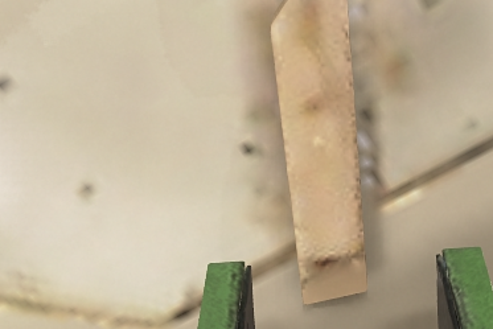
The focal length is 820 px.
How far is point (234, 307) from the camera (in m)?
0.144
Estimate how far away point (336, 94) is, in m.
0.191
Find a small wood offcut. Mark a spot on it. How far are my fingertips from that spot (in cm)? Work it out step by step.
Where the fingertips would meet: at (344, 298), depth ≈ 16.4 cm
Small wood offcut: at (331, 219), depth ≈ 20.7 cm
Forward = object depth - fingertip depth = 20.7 - 16.4 = 4.3 cm
Right of the fingertips ≈ -0.3 cm
Down from the fingertips ≈ -1.4 cm
Distance = sqrt(forward^2 + right^2 + down^2) = sqrt(4.3^2 + (-0.3)^2 + (-1.4)^2) = 4.5 cm
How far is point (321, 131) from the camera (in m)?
0.195
